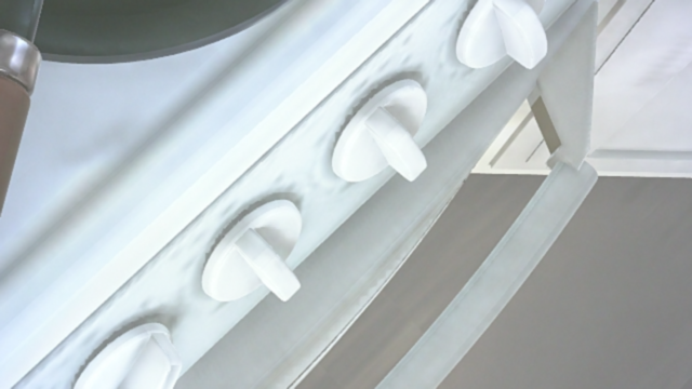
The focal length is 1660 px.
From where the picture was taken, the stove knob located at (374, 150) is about 26.1 inches away.
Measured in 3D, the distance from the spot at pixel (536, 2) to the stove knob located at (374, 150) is 3.7 inches.
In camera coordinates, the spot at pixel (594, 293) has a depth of 59.8 inches.
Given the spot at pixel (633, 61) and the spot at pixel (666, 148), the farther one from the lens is the spot at pixel (666, 148).
